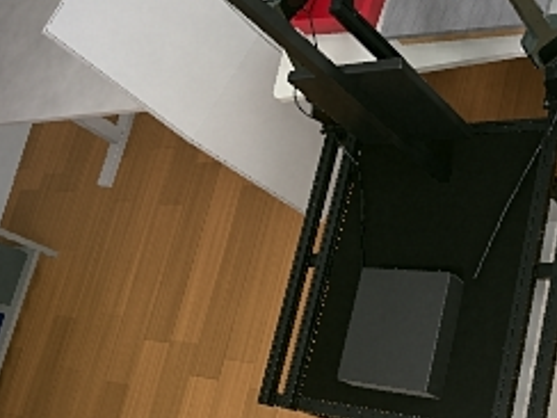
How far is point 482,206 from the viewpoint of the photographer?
187.5cm

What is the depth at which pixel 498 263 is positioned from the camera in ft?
5.886

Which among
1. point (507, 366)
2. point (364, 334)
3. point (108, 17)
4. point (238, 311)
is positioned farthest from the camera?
point (238, 311)

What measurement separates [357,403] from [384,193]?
0.514 meters

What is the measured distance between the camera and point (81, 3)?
2334mm

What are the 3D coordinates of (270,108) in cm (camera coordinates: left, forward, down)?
(2.4, 283.3, -33.0)

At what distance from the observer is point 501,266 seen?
1789 millimetres

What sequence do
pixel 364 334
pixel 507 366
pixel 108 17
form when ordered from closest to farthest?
pixel 507 366 < pixel 364 334 < pixel 108 17

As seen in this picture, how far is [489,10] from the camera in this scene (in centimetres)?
200.8

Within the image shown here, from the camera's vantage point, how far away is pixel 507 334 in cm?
169.1

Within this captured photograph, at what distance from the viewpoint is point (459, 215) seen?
190.3cm

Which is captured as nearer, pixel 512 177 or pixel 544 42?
pixel 544 42

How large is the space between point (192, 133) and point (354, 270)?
88.5 cm

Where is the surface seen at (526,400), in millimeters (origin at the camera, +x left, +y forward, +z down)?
(-565, 1891, 437)

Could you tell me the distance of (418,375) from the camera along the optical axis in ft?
5.678

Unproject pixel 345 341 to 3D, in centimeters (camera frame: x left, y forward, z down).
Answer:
(-15.0, 188.0, 29.5)

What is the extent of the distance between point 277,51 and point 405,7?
66.0 centimetres

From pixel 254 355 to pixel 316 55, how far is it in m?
1.773

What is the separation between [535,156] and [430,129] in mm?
250

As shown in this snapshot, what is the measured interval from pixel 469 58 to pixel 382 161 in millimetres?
330

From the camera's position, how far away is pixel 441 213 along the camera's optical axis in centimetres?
193.7

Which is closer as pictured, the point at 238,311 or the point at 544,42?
the point at 544,42
